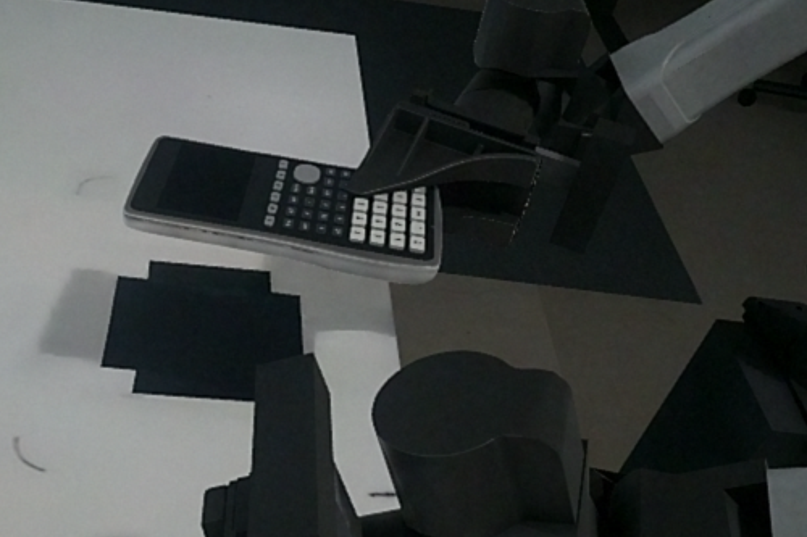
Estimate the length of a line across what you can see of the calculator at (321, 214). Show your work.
Physical size ~ 18.6 cm
Edges: (135, 176), (442, 239)
Apparent size = sqrt((442 - 135)**2 + (239 - 176)**2) = 313 px
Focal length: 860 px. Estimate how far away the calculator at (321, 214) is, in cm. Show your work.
Depth = focal length * physical size / apparent size = 860 * 18.6 / 313 = 51.1 cm
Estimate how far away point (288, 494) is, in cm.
30.0
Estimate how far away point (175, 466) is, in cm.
57.5
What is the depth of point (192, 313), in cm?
68.5
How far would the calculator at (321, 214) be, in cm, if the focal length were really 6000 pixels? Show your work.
Depth = focal length * physical size / apparent size = 6000 * 18.6 / 313 = 356.5 cm
